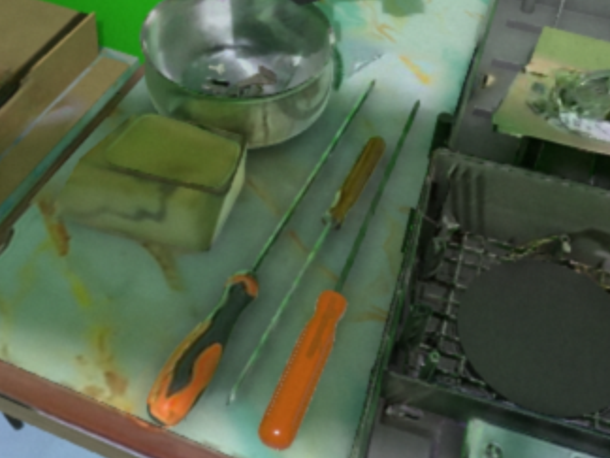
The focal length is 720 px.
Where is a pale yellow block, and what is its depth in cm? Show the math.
Position in the image: (181, 208)
Edges: (79, 158), (236, 197)
Size in pixels = √((236 − 79)² + (197 − 158)²) = 162 px
Actual size ≈ 9.4 cm
Distance = focal length × actual size ÷ size in pixels = 720 × 9.4 ÷ 162 = 41.8 cm
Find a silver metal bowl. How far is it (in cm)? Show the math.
Position in the image: (273, 25)
Edges: (143, 20), (329, 93)
Size in pixels = √((329 − 143)² + (93 − 20)²) = 200 px
Actual size ≈ 13.2 cm
Distance = focal length × actual size ÷ size in pixels = 720 × 13.2 ÷ 200 = 47.5 cm
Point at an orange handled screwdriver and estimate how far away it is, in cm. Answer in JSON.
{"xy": [287, 396], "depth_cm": 34.2}
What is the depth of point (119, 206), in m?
0.415
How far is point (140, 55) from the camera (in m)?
1.349
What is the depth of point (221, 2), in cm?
51.7
